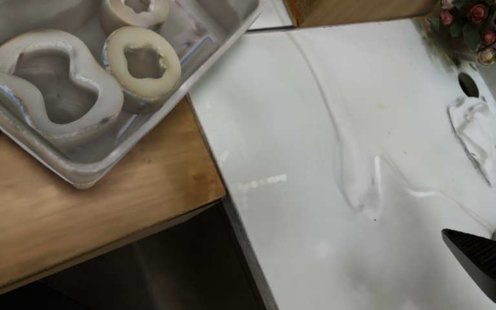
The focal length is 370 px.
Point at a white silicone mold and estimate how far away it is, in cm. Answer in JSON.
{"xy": [110, 88], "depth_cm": 28.1}
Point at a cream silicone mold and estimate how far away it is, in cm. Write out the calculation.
Location: (130, 86)
Opposite edges: (115, 31), (168, 94)
Size in the image = √((168 − 115)² + (94 − 31)²) = 82 px
True size ≈ 6.6 cm
Depth = focal length × true size / size in the image = 370 × 6.6 / 82 = 29.8 cm
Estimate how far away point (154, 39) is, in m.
0.32
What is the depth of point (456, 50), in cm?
61.4
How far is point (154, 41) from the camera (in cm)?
31.6
